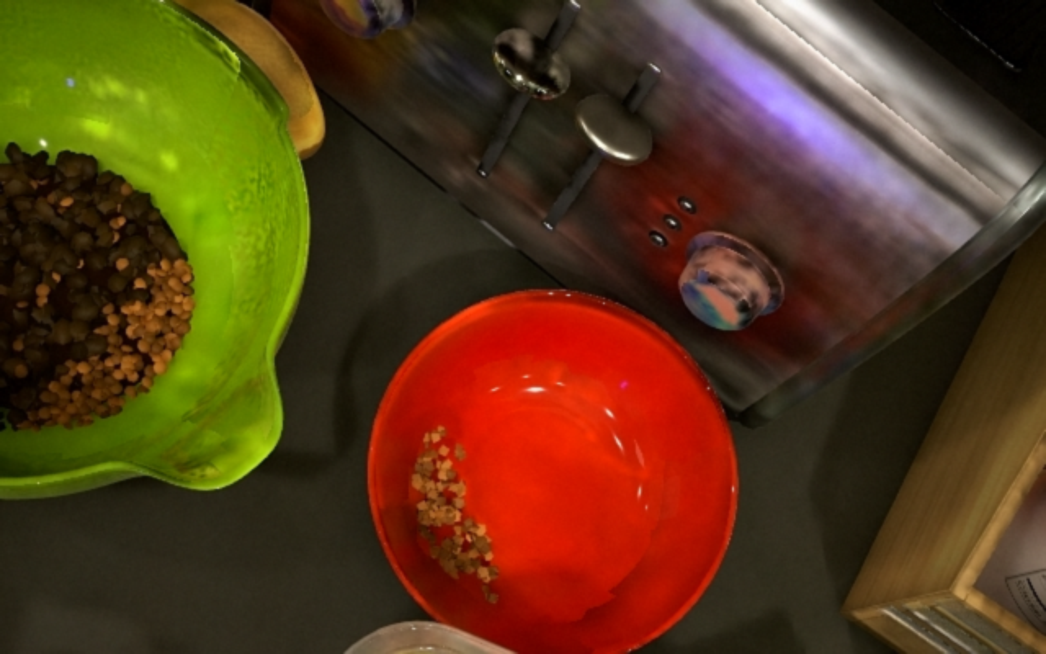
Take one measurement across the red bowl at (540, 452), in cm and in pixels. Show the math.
Actual size ≈ 14.0 cm
Edge pixels: (368, 471), (737, 471)
Size in pixels = 737 − 368 = 369 px
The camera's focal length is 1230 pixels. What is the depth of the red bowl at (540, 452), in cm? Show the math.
Depth = focal length × actual size / size in pixels = 1230 × 14.0 / 369 = 46.7 cm
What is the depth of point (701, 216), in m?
0.433
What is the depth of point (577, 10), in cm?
40.0
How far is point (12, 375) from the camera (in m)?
0.462
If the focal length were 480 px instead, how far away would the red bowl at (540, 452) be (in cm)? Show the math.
Depth = focal length × actual size / size in pixels = 480 × 14.0 / 369 = 18.2 cm
